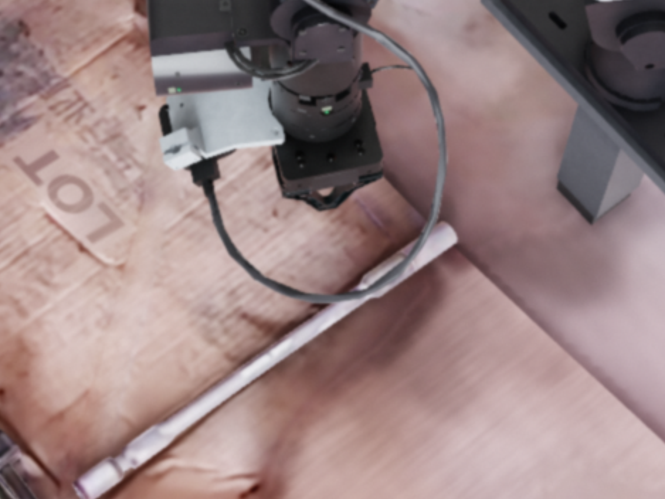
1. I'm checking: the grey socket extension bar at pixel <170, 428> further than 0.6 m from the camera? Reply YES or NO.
YES
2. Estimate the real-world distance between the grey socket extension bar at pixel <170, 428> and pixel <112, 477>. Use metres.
0.05
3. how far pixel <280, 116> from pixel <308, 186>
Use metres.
0.05
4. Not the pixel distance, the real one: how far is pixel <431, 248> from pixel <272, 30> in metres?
0.29
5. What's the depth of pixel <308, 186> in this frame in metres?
1.24
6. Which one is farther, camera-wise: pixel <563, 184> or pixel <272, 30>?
pixel <563, 184>
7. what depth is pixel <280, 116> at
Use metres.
1.23
